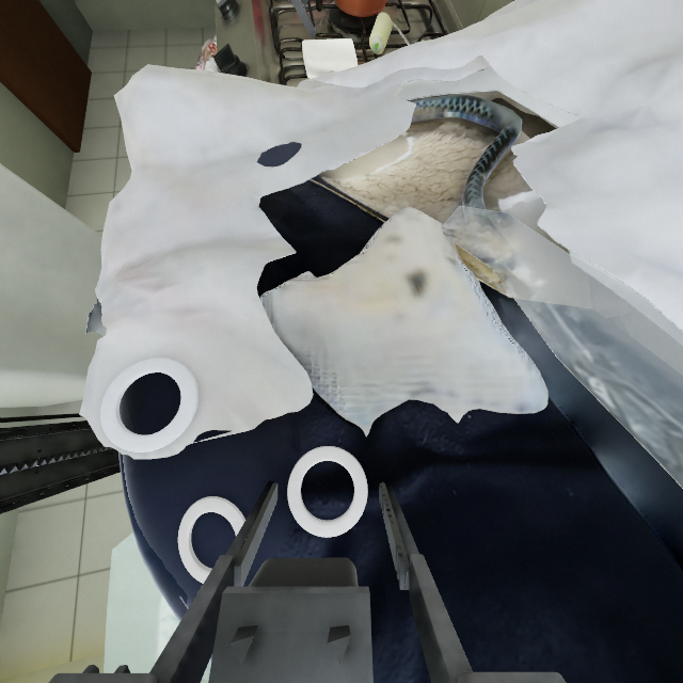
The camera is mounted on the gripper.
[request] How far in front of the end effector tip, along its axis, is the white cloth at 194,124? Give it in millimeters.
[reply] Roughly 63 mm ahead of the tips.
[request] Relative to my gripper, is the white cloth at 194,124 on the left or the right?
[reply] From what I can see, left.
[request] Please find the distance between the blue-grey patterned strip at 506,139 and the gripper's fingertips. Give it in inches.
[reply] 12.4 in.
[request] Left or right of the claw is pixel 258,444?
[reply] Should be left.
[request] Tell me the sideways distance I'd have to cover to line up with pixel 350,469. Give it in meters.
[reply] 0.015 m to the right, approximately.
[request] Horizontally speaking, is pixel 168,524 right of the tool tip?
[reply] No
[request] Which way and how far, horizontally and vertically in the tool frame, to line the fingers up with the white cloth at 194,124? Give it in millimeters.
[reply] Shift 130 mm to the left and 305 mm up.
